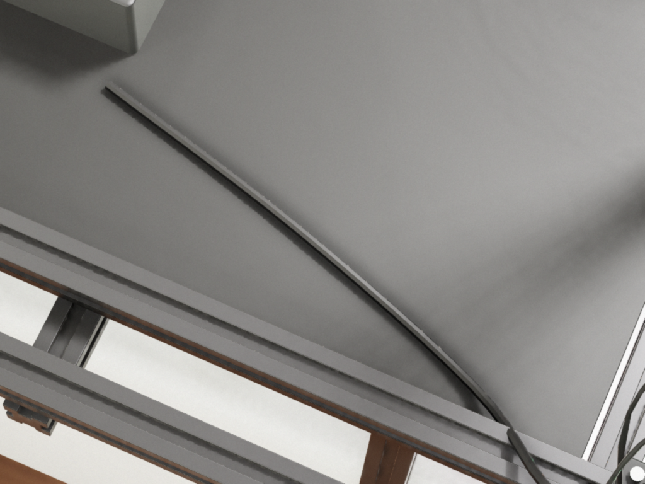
Is pixel (78, 85) less than 0.64 m away from where the picture was taken?
A. No
B. Yes
=> A
the camera and pixel (130, 288) less than 2 m apart?
A. Yes
B. No
=> A
What's the depth of pixel (237, 82) in this frame?
A. 0.73 m
B. 1.33 m
C. 0.40 m
=> B
Can you estimate how far pixel (78, 85) is from pixel (237, 82)?
A. 0.10 m
B. 0.20 m
C. 0.38 m
=> A
Tell me the distance from the viewpoint to pixel (37, 416).
A. 0.48 m
B. 1.26 m
C. 0.30 m
D. 0.78 m
=> B
Tell me the distance from the viewpoint to pixel (167, 82).
A. 1.33 m
B. 2.76 m
=> A
So how far away from us is pixel (313, 2) in this picture?
A. 2.74 m
B. 1.36 m
C. 0.95 m
D. 1.93 m
=> B
